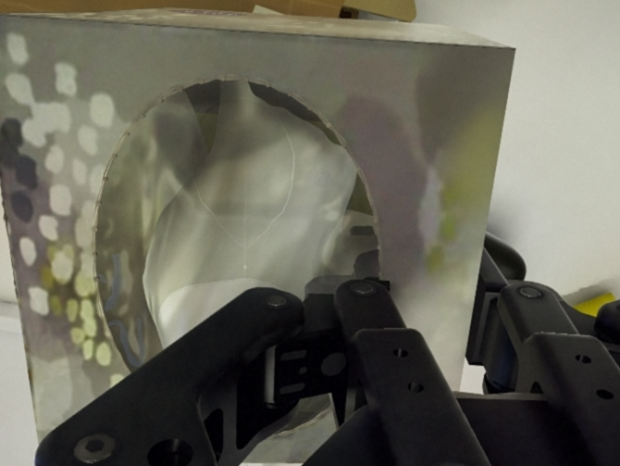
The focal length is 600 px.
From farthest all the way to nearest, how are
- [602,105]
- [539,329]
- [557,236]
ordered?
[557,236]
[602,105]
[539,329]

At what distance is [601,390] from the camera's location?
0.090m

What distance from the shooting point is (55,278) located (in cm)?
14.4

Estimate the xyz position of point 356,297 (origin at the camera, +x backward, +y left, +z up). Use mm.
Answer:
(-121, -9, -13)

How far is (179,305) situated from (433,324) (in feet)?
0.197

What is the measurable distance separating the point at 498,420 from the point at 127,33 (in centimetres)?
10.1

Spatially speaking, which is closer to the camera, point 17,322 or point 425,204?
point 425,204

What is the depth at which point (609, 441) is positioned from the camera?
0.261 feet

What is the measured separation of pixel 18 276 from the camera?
0.478 feet

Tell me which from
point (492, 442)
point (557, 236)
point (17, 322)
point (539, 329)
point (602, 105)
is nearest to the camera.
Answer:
point (492, 442)

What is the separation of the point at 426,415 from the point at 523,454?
0.016 m

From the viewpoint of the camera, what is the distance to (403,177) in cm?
12.7

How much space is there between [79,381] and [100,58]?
0.082 metres

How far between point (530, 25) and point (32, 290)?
32.2 cm

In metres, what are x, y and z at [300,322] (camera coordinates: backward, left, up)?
(-0.117, 0.002, -0.017)

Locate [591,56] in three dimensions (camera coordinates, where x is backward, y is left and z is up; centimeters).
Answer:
(-36.1, -17.0, 10.6)

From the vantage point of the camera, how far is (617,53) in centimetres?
35.9

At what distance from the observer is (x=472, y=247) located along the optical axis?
13.2cm

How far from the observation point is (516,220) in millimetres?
404

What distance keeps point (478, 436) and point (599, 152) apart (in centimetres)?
34.4

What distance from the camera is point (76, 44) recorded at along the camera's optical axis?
124mm

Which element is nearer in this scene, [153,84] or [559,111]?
[153,84]

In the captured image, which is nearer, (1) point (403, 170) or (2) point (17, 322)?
(1) point (403, 170)
